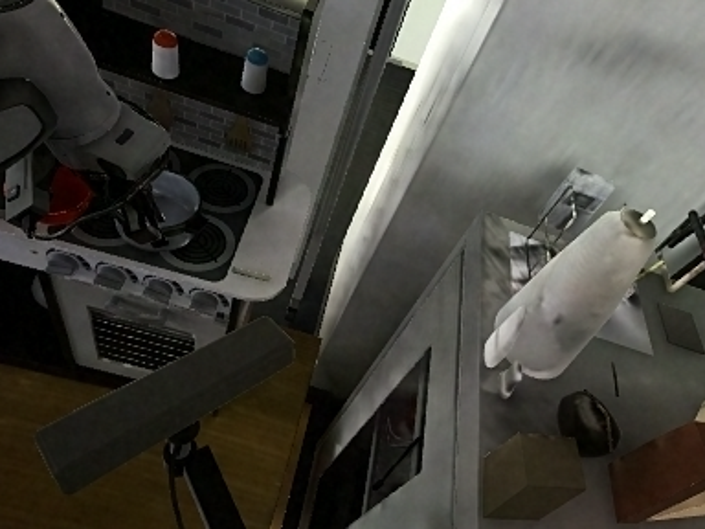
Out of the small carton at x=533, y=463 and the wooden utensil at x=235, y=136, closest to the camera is the small carton.
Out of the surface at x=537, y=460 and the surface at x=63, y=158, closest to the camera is the surface at x=537, y=460.
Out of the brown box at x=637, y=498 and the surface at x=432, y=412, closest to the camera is the brown box at x=637, y=498.
